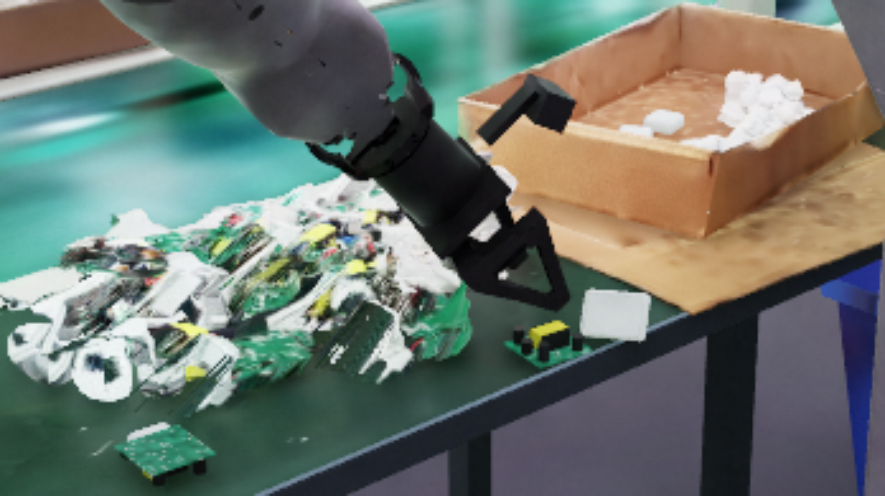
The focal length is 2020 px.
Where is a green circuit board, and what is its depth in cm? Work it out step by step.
Pixel: (545, 342)
Edge pixels: (507, 345), (647, 306)
Size in pixels = √((647 − 507)² + (345 − 306)²) = 145 px
True size ≈ 10.3 cm
Distance from the camera = focal length × true size / size in pixels = 2020 × 10.3 / 145 = 143.5 cm
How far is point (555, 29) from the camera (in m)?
2.156
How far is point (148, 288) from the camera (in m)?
1.382
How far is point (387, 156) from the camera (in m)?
1.305
